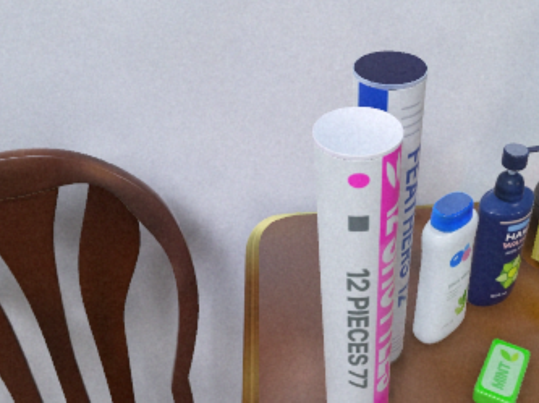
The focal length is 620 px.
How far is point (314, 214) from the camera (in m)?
1.00
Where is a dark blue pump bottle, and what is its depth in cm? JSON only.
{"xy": [513, 198], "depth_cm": 74.4}
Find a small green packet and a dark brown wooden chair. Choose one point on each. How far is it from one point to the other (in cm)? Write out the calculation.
Small green packet: at (512, 364), depth ≈ 74.5 cm
Dark brown wooden chair: at (110, 233), depth ≈ 80.9 cm
Offset in the image plane ≈ 53.1 cm
Depth offset = 80.9 - 74.5 = 6.4 cm
Total distance = sqrt(offset in the image plane^2 + depth offset^2) = sqrt(53.1^2 + 6.4^2) = 53.5 cm
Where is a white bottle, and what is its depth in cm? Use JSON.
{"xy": [441, 238], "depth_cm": 69.1}
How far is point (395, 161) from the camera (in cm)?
47.9
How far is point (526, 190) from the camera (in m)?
0.77
